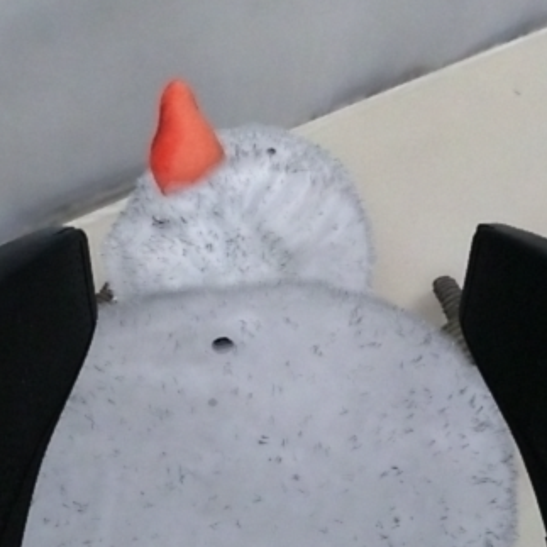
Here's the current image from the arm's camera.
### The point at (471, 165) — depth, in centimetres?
About 26.8 cm

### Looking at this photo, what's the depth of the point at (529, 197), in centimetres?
About 26.1 cm

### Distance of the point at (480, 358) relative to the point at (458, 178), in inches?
About 7.9 in

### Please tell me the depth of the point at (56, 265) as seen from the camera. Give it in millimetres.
About 75 mm

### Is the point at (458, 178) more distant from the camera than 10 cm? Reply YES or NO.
YES

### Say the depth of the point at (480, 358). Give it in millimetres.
About 88 mm

